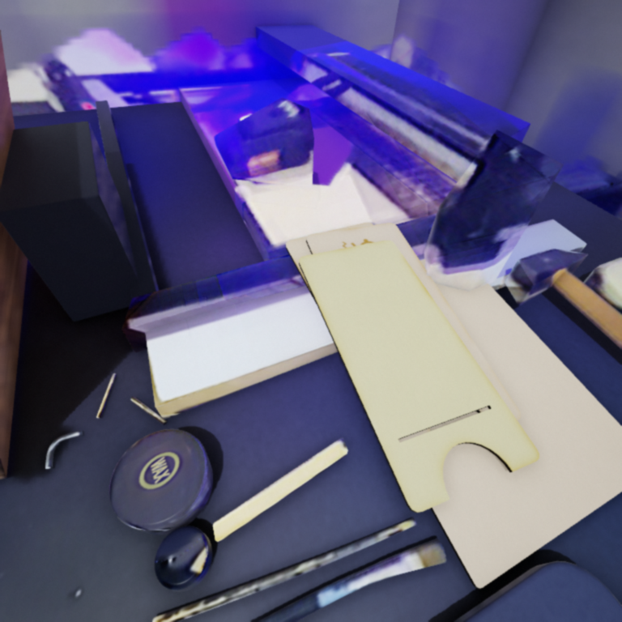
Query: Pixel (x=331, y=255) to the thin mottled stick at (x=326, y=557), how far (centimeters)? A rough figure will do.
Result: The straight-line distance between pixel (x=331, y=255) and the thin mottled stick at (x=326, y=557) is 22 centimeters.
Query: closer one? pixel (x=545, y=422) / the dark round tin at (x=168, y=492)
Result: From the camera's viewpoint, the closer of pixel (x=545, y=422) and the dark round tin at (x=168, y=492) is the dark round tin at (x=168, y=492).
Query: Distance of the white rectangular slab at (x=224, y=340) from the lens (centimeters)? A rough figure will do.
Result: Looking through the camera, the white rectangular slab at (x=224, y=340) is about 27 centimeters away.
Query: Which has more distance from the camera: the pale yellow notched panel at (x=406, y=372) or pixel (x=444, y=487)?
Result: Measured from the camera, the farther of pixel (x=444, y=487) and the pale yellow notched panel at (x=406, y=372) is the pale yellow notched panel at (x=406, y=372).
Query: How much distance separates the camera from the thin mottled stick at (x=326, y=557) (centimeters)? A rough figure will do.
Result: The thin mottled stick at (x=326, y=557) appears at a camera distance of 19 centimeters.
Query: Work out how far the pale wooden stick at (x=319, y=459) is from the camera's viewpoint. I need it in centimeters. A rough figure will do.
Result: The distance between the lens and the pale wooden stick at (x=319, y=459) is 22 centimeters.
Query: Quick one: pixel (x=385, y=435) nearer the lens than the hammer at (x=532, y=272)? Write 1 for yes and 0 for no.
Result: 1
